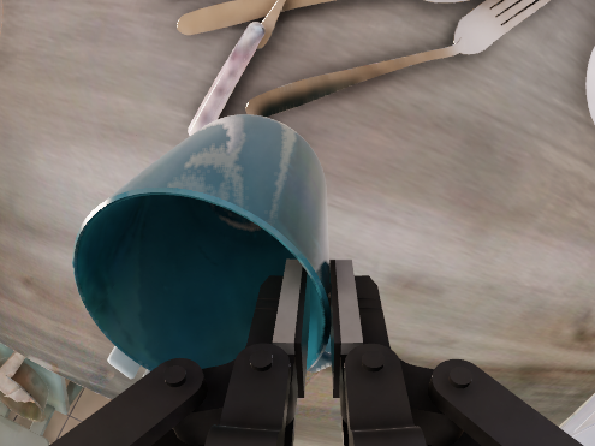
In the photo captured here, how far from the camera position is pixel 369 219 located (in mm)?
246

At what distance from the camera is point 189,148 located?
0.118m

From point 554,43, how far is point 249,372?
0.797 feet

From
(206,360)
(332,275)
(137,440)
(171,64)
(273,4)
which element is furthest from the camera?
(171,64)

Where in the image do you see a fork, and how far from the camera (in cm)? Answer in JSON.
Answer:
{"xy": [483, 23], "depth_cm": 18.1}

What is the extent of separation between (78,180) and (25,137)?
0.192 feet

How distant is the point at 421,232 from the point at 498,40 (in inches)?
5.28

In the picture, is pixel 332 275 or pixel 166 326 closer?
pixel 332 275

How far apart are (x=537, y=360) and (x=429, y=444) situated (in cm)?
30.9

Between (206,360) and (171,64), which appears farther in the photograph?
(171,64)

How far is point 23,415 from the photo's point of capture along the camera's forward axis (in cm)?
110.0

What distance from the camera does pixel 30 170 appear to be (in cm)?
24.9

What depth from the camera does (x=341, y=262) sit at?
0.112m

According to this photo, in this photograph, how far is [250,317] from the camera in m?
0.158

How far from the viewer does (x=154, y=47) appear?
0.674 feet

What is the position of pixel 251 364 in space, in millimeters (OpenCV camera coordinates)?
(-10, 30, 76)

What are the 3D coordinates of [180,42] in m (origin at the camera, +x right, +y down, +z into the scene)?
(-0.070, -0.106, 0.204)

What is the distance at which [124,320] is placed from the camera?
130 mm
